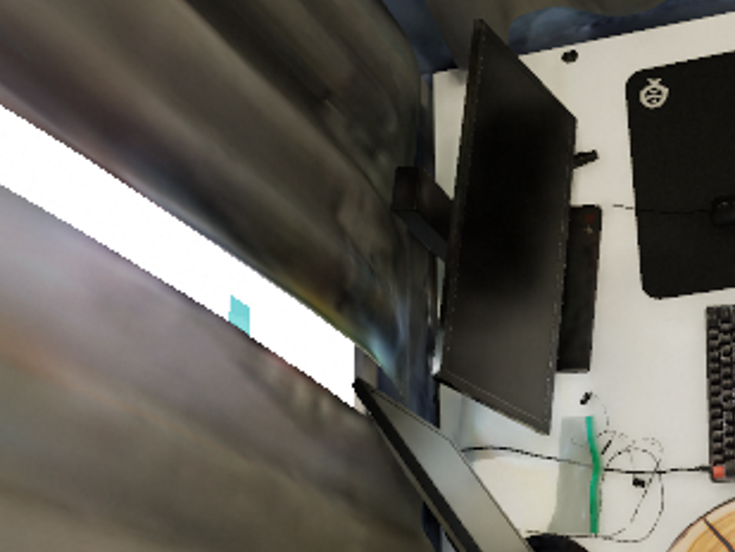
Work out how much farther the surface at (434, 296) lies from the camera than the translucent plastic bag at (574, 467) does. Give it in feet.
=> ~1.0 feet
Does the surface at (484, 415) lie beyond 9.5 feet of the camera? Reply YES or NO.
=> NO
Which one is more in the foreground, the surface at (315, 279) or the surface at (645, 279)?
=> the surface at (315, 279)
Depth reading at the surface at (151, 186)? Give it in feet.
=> ~4.4 feet
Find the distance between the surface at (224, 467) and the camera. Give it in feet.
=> ~4.6 feet
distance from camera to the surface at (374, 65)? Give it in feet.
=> ~6.1 feet
